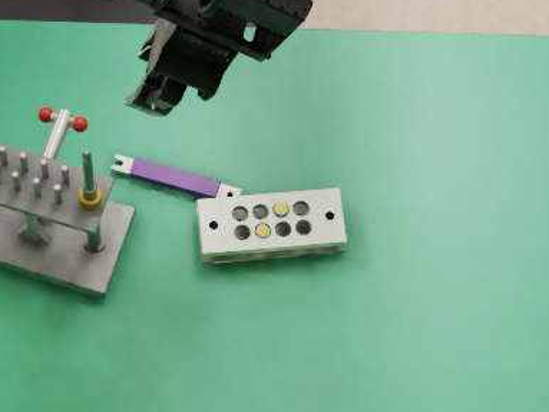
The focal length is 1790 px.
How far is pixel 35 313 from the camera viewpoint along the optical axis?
181.5 centimetres

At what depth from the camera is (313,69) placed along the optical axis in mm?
1939

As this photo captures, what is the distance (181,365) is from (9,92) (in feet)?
1.162

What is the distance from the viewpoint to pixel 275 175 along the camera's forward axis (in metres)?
1.889

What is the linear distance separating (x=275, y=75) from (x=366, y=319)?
0.290 m

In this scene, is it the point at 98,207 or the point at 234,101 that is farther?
the point at 234,101

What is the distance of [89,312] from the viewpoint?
181.9 centimetres

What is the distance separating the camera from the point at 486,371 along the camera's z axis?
71.68 inches

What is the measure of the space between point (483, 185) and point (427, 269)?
114 millimetres

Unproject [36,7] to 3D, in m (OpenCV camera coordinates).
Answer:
(-0.346, -0.288, 2.602)

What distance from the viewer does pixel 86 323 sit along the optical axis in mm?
1814

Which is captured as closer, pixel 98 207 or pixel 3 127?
pixel 98 207

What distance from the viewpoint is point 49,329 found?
5.936 ft

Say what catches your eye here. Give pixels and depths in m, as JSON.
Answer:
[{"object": "pin plate", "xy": [19, 178], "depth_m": 1.700}, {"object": "white tray", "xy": [330, 236], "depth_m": 1.832}, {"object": "purple bar", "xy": [152, 172], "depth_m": 1.868}, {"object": "cylindrical handle", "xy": [62, 122], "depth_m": 1.779}]

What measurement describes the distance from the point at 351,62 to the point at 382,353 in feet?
1.085

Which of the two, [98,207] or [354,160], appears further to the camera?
[354,160]

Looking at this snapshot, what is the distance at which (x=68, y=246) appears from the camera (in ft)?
5.987

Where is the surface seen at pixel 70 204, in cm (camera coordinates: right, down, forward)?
(-19.6, -0.1, 172.3)
